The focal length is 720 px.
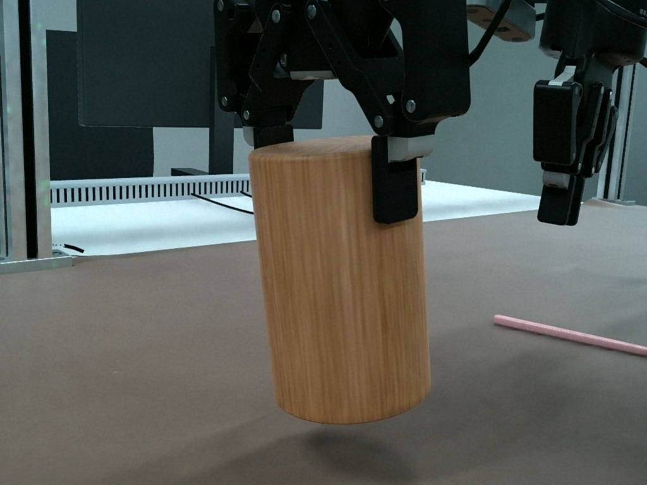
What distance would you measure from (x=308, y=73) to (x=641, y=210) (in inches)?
49.70

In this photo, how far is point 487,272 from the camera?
0.812 meters

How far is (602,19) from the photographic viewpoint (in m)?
0.498

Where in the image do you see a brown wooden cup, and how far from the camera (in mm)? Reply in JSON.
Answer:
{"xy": [340, 280], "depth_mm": 315}

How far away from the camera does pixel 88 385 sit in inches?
17.66

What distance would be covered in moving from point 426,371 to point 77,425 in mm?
194

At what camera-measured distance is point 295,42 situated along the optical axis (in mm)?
326

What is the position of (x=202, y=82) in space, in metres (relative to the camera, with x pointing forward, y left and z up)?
(1.505, 0.254, 0.336)

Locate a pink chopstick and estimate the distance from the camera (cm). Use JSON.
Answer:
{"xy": [598, 341], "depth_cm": 56.6}

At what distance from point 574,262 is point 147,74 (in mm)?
920

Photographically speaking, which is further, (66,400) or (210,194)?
(210,194)

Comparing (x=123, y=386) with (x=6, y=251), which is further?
(x=6, y=251)

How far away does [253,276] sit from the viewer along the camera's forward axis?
74.4 centimetres

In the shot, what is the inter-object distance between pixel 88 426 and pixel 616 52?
0.425 m

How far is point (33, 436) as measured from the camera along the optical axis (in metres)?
0.380

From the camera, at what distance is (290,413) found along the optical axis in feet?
1.131

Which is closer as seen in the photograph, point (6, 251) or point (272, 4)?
point (272, 4)

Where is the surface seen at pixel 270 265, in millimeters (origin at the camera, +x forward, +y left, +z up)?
(331, 25, -11)

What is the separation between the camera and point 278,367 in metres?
0.345
